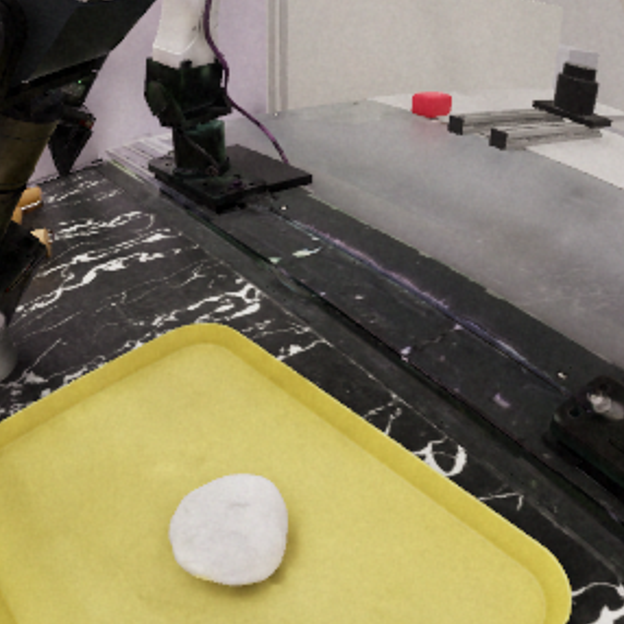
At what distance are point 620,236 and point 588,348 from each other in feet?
0.871

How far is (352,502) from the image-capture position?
10.85 inches

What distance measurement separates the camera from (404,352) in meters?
0.393

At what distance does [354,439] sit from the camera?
0.312 meters

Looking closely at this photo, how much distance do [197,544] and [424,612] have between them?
0.107 metres

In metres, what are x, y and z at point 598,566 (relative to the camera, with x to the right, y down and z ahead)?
(0.147, 0.124, 0.239)

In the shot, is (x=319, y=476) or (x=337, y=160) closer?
(x=319, y=476)

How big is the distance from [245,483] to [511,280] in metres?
0.326

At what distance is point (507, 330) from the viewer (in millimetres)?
413

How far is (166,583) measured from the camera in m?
0.236

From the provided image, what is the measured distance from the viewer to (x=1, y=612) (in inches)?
8.32

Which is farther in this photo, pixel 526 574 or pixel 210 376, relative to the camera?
pixel 210 376

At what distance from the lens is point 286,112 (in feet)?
3.319

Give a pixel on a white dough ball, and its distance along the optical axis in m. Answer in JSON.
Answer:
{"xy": [232, 511], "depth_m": 0.246}

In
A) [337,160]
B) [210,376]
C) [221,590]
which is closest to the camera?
[221,590]

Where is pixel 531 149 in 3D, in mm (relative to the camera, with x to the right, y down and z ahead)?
(353, -282, 866)

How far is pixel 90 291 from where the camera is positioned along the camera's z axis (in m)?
0.473

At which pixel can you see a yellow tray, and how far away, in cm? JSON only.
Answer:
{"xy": [354, 614], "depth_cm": 22.2}

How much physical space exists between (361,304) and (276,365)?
0.380 ft
